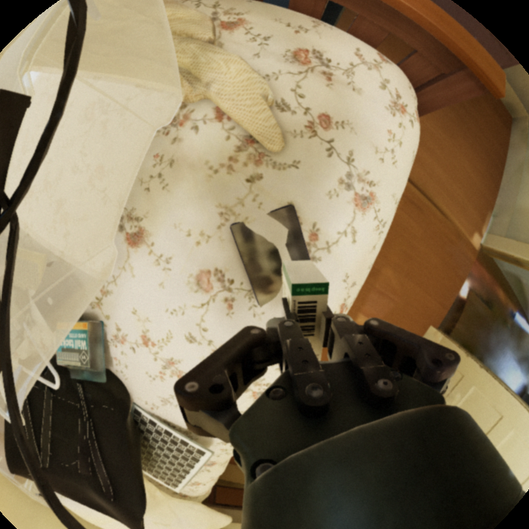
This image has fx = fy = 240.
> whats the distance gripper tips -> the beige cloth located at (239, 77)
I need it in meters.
0.274
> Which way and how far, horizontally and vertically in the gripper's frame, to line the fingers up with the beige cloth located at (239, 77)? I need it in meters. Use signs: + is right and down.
-0.053, -0.239
